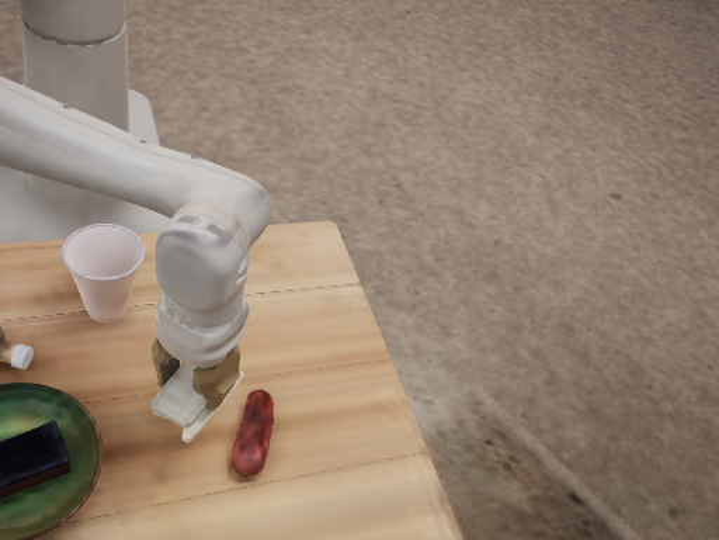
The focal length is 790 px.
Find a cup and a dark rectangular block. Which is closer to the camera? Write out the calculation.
Cup: at (100, 260), depth ≈ 110.3 cm
Dark rectangular block: at (49, 449), depth ≈ 91.1 cm
Comparison: 91.1 < 110.3
Closer: dark rectangular block
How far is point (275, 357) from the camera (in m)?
1.127
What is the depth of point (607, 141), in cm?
255.3
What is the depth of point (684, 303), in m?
2.081
